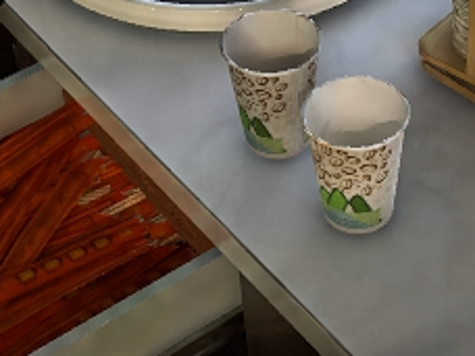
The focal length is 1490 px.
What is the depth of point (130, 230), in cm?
146.2
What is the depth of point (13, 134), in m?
1.571
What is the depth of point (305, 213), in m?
1.291
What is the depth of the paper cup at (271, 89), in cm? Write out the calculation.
Physical span ~ 13.5 cm
Opposite edges: (271, 8), (271, 157)
Span in pixels = 157 - 8 = 149 px
Distance from the camera = focal length * physical span / span in pixels = 1490 * 13.5 / 149 = 135.0 cm
